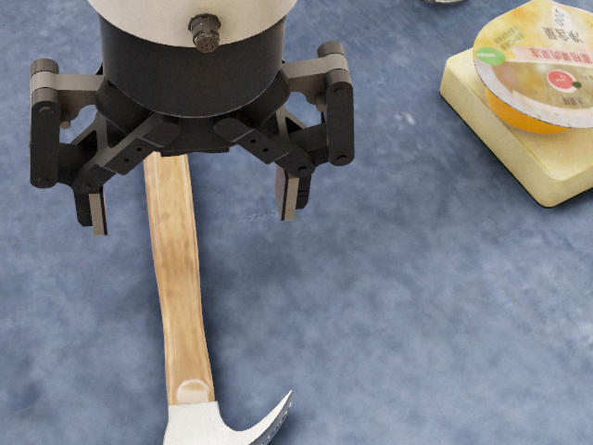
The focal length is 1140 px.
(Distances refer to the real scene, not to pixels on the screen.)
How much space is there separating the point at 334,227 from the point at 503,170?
4.54 inches

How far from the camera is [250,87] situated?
45.2 centimetres

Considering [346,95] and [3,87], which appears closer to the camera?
[346,95]

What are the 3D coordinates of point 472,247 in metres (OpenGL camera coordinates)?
(0.101, -0.015, -0.654)

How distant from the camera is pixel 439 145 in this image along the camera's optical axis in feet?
2.29

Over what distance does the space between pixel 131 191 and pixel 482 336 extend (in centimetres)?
21.6

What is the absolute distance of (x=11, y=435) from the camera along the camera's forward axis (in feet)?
1.85

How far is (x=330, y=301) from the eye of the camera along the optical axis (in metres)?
0.62

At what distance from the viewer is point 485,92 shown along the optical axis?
68.8cm

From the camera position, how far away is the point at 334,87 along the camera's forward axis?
48.9 cm

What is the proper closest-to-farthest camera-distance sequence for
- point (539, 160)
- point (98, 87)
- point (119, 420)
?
point (98, 87), point (119, 420), point (539, 160)

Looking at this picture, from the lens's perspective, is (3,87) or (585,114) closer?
(585,114)

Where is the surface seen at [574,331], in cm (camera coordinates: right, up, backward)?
(15.2, -6.0, -62.6)

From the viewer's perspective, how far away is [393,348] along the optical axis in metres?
0.61

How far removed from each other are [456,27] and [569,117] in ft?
0.49

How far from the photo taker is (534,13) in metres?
0.69

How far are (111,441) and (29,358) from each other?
0.213ft
